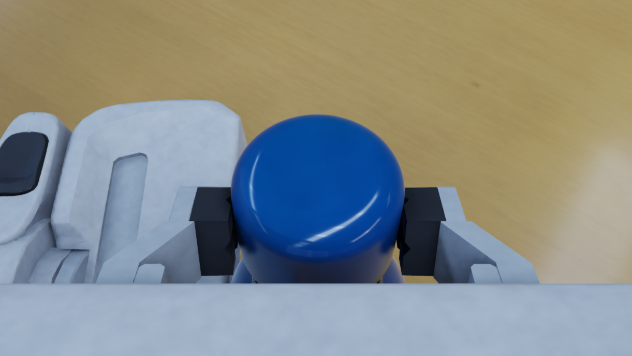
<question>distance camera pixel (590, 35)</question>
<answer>Roughly 51.1 cm.</answer>
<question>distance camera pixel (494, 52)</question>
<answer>Roughly 50.6 cm.</answer>
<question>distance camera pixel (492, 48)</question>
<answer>Roughly 50.7 cm.</answer>
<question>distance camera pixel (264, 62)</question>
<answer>Roughly 50.5 cm.</answer>
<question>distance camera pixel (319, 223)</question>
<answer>Roughly 15.2 cm.</answer>
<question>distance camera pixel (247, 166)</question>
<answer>Roughly 16.2 cm.</answer>
